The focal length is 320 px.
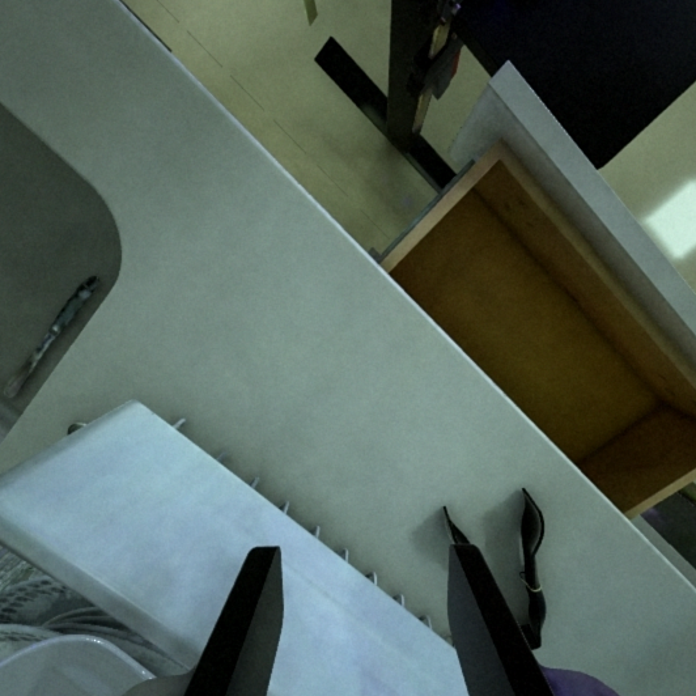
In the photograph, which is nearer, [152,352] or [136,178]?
[136,178]

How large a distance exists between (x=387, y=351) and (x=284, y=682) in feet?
0.65

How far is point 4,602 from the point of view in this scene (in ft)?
0.93

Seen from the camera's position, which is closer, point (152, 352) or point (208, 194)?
point (208, 194)

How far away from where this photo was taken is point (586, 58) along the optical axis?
0.27 meters

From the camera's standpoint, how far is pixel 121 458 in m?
0.20

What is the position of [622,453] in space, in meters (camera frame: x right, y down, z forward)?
(0.343, 0.130, 0.386)

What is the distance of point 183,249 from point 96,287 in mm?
250

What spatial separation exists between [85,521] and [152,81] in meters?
0.26

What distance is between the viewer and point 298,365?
0.833 ft

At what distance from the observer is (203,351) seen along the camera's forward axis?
259mm

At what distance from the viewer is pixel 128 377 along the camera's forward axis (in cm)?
27.2

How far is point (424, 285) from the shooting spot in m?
0.39

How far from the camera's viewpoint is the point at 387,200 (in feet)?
3.25

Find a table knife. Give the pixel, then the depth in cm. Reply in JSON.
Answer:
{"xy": [54, 330], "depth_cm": 42.5}

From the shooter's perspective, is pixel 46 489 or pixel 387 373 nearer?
pixel 46 489

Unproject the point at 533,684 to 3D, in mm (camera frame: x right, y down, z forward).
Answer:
(27, 49, 46)

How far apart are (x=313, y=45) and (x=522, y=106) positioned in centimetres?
97.9
